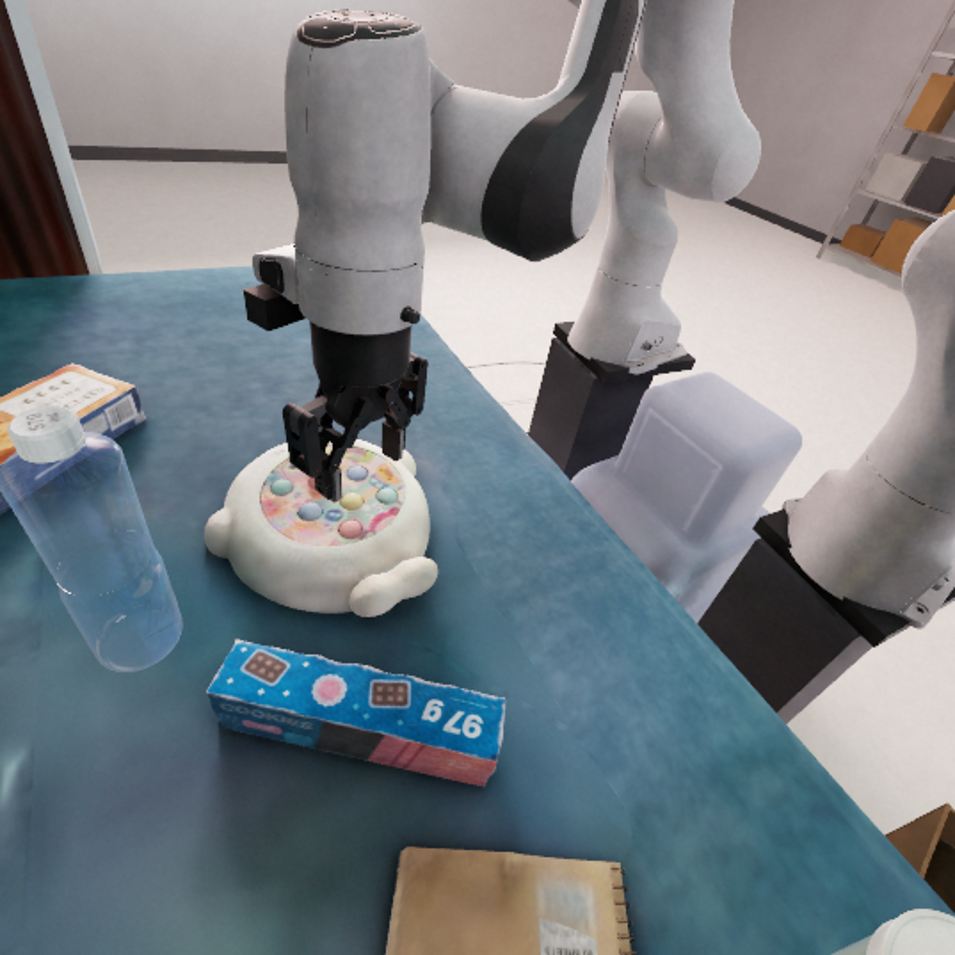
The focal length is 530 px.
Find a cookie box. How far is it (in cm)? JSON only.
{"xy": [244, 694], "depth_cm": 37.6}
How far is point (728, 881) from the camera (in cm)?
38.2
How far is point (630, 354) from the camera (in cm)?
89.8
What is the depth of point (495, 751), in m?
0.376
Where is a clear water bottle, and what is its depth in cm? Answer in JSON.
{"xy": [102, 521], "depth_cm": 33.2}
